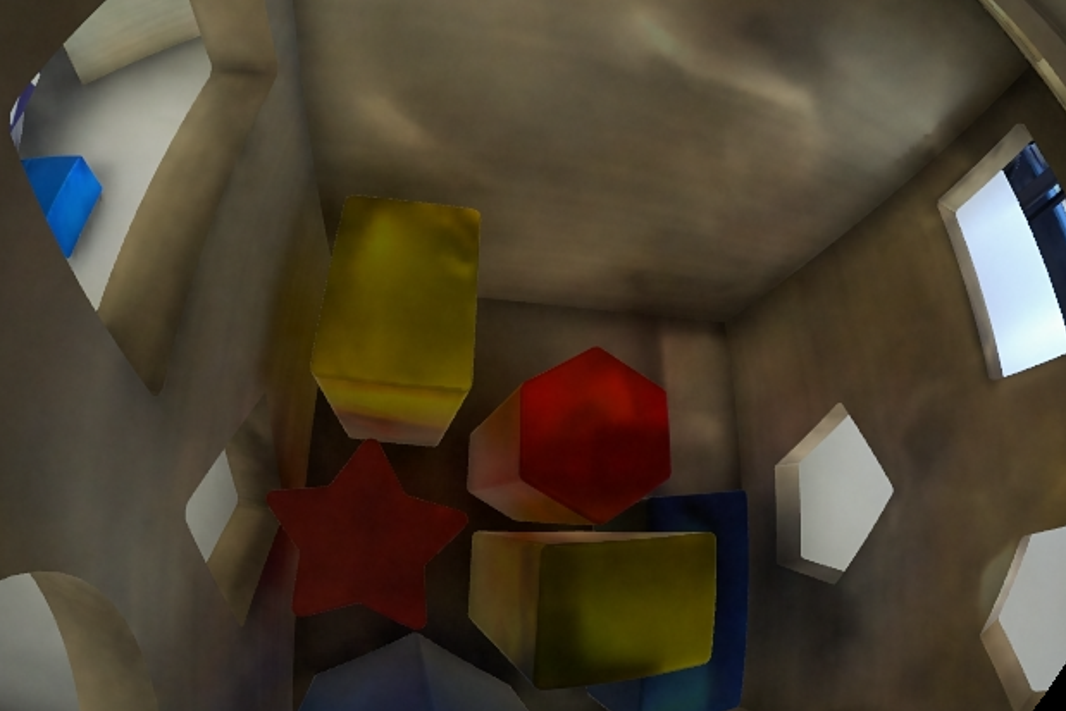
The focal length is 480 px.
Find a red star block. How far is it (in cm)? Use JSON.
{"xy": [347, 555], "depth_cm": 6.2}
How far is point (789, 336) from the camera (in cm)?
10.9
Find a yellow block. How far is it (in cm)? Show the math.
Pixel: (402, 293)
Opposite edges: (320, 312), (474, 330)
Apparent size = sqrt((474 - 320)**2 + (330 - 312)**2) = 155 px
True size ~ 2.2 cm
Depth = focal length * true size / apparent size = 480 * 2.2 / 155 = 6.8 cm
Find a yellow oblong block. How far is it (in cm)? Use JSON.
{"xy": [629, 620], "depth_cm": 5.3}
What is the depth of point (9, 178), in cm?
1.5
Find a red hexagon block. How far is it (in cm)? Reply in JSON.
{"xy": [584, 436], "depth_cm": 6.6}
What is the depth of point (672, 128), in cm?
7.0
